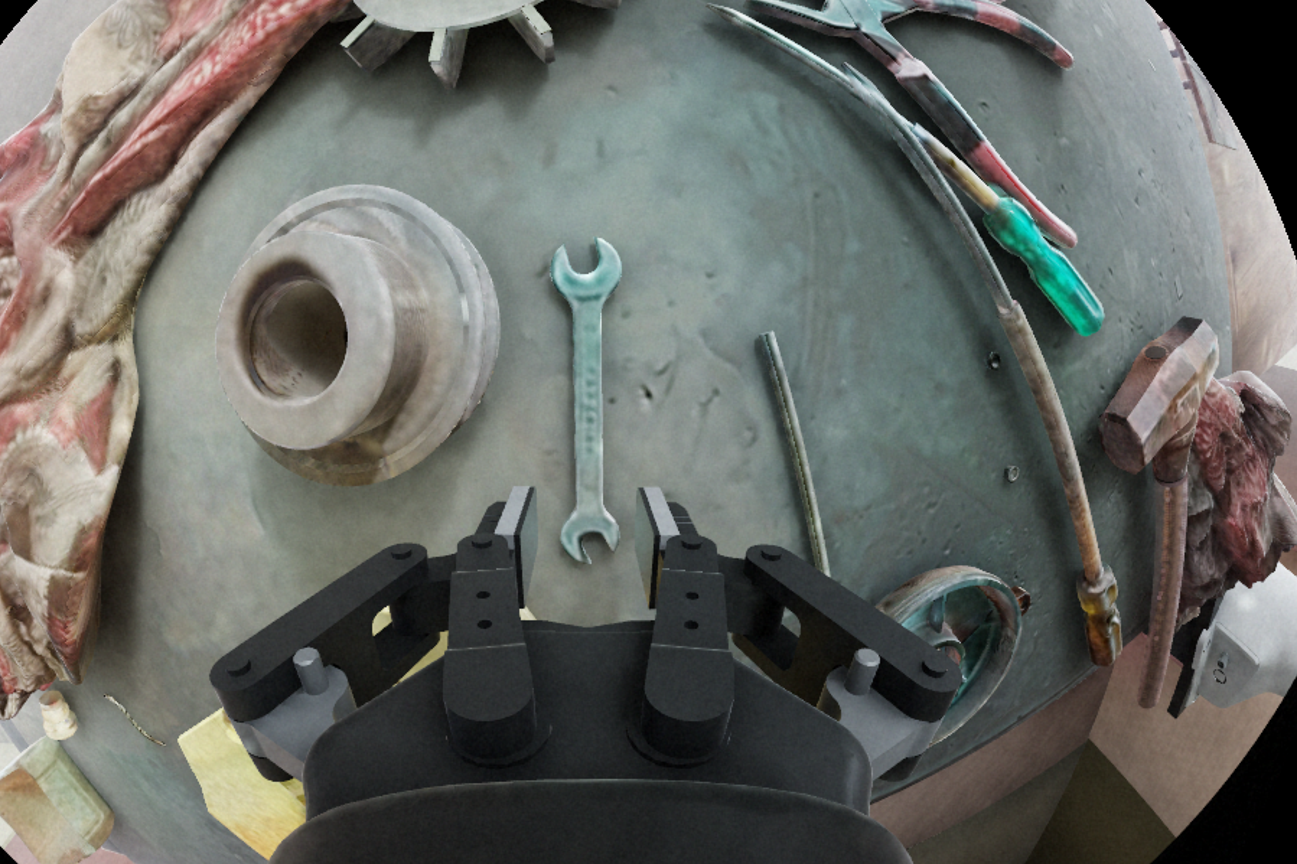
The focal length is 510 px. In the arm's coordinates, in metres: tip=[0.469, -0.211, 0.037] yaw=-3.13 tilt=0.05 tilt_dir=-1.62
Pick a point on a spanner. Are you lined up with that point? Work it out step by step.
Spanner: at (589, 413)
Going straight down, the gripper lands at: (585, 492)
Gap right in the image ≈ 0.001 m
Gap up in the image ≈ 0.029 m
Image right, in the arm's axes = (cos(yaw), sin(yaw)) = (cos(-3.13), sin(-3.13)) = (-1.000, -0.012)
Image up, in the arm's axes = (-sin(yaw), cos(yaw)) = (0.012, -1.000)
Move = gap right × image right + gap up × image up = 0.001 × (-1.000, -0.012) + 0.029 × (0.012, -1.000) = (-0.001, -0.029) m
Goal = tip + move = (0.469, -0.211) + (-0.001, -0.029) = (0.468, -0.240) m
Distance to move = √((-0.001)² + (-0.029)²) = 0.029 m
Lined up (within 0.02 m)? 0.029 ≥ 0.02, so no
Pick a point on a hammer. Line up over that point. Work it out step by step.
Hammer: at (1127, 424)
Going straight down, the gripper lands at: (585, 492)
Gap right in the image ≈ 0.266 m
Gap up in the image ≈ 0.045 m
Image right, in the arm's axes = (cos(yaw), sin(yaw)) = (cos(-3.13), sin(-3.13)) = (-1.000, -0.012)
Image up, in the arm's axes = (-sin(yaw), cos(yaw)) = (0.012, -1.000)
Move = gap right × image right + gap up × image up = 0.266 × (-1.000, -0.012) + 0.045 × (0.012, -1.000) = (-0.265, -0.048) m
Goal = tip + move = (0.469, -0.211) + (-0.265, -0.048) = (0.204, -0.259) m
Distance to move = √((-0.265)² + (-0.048)²) = 0.269 m
Lined up before the move (within 0.02 m)? 0.269 ≥ 0.02, so no
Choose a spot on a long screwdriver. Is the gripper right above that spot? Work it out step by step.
Long screwdriver: at (1104, 639)
Going straight down, the gripper lands at: (585, 492)
Gap right in the image ≈ 0.333 m
Gap up in the image ≈ -0.092 m
Image right, in the arm's axes = (cos(yaw), sin(yaw)) = (cos(-3.13), sin(-3.13)) = (-1.000, -0.012)
Image up, in the arm's axes = (-sin(yaw), cos(yaw)) = (0.012, -1.000)
Move = gap right × image right + gap up × image up = 0.333 × (-1.000, -0.012) + (-0.092) × (0.012, -1.000) = (-0.334, 0.088) m
Goal = tip + move = (0.469, -0.211) + (-0.334, 0.088) = (0.135, -0.123) m
Distance to move = √((-0.334)² + 0.088²) = 0.345 m
Lined up (within 0.02 m)? 0.345 ≥ 0.02, so no
